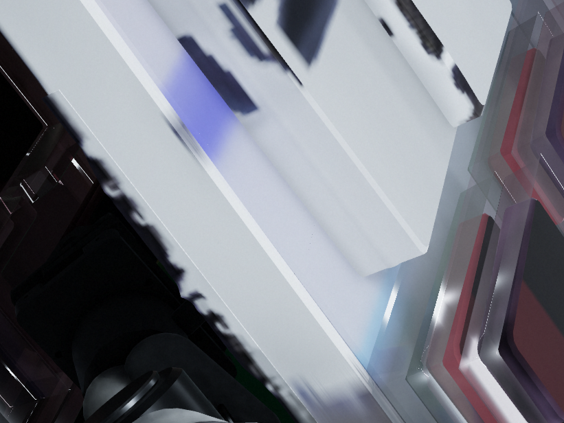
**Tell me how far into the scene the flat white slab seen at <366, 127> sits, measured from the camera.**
Somewhere near 0.691 meters.

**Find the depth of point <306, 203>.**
Somewhere near 0.694 meters.

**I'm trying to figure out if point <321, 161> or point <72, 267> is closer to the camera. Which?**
Should be point <321, 161>.

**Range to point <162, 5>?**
Its depth is about 0.650 meters.

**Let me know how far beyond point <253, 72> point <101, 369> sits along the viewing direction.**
About 0.128 meters further away.

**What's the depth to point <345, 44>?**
Looks like 0.702 meters.

